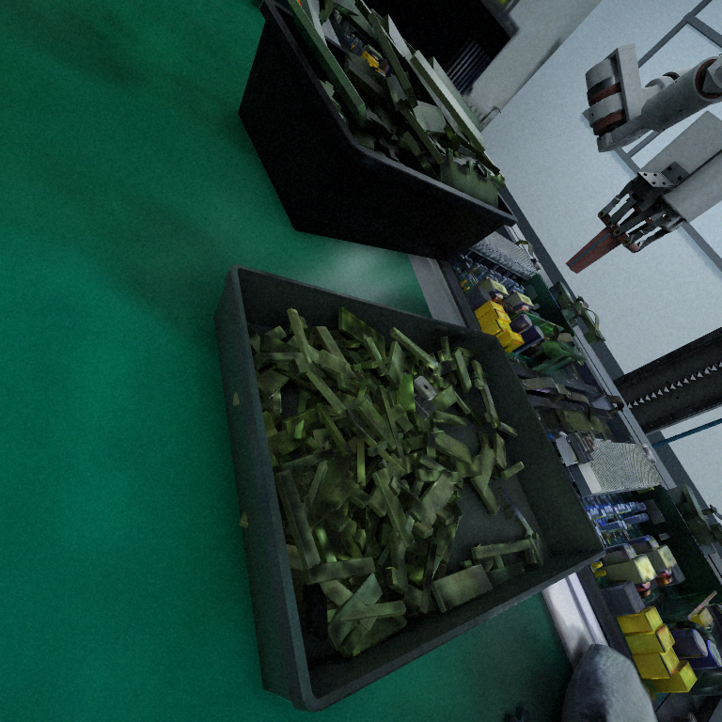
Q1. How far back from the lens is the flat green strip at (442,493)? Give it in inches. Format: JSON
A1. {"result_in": 8.8}

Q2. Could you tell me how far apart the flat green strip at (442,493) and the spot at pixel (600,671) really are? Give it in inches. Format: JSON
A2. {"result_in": 5.4}

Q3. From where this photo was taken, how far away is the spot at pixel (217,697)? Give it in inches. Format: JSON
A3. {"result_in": 5.5}

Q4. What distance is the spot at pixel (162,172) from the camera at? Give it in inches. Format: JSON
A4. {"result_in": 10.2}

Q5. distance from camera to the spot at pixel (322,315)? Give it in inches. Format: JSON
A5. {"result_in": 9.8}

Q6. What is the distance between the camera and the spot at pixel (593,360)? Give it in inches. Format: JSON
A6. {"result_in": 25.3}

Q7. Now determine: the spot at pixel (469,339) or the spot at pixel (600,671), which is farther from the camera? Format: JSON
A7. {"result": "spot at pixel (469,339)"}

